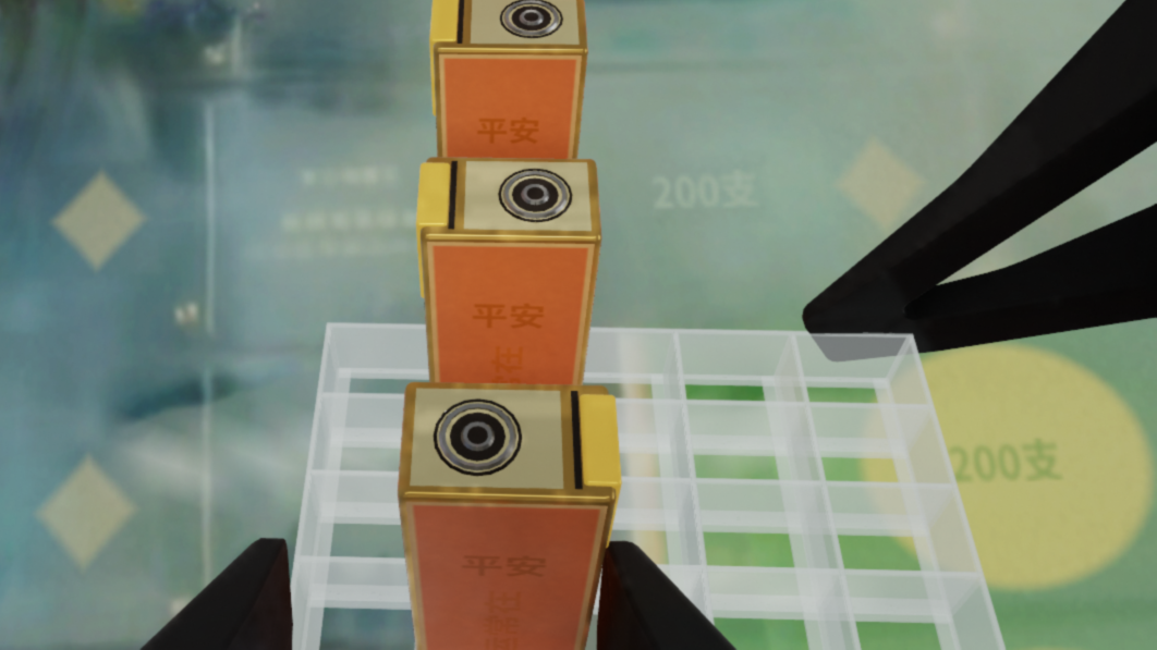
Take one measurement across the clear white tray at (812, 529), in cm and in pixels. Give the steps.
Actual span: about 4.6 cm
Edge pixels: (792, 619), (797, 330)
Apparent span = sqrt((797 - 792)^2 + (619 - 330)^2) = 289 px
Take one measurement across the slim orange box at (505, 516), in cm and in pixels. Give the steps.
Actual span: about 1.7 cm
Edge pixels: (400, 516), (615, 516)
Apparent span = 615 - 400 = 215 px
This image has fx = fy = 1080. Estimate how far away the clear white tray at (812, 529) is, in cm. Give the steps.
Depth = focal length * actual span / apparent span = 1080 * 4.6 / 289 = 17.2 cm
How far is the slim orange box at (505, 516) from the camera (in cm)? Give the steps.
Depth = focal length * actual span / apparent span = 1080 * 1.7 / 215 = 8.5 cm
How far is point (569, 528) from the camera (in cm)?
8.8
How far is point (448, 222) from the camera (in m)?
0.104
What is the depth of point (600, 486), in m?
0.086
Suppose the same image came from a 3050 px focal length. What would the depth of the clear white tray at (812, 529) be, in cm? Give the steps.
Depth = focal length * actual span / apparent span = 3050 * 4.6 / 289 = 48.5 cm
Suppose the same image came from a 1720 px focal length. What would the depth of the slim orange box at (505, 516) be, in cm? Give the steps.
Depth = focal length * actual span / apparent span = 1720 * 1.7 / 215 = 13.6 cm
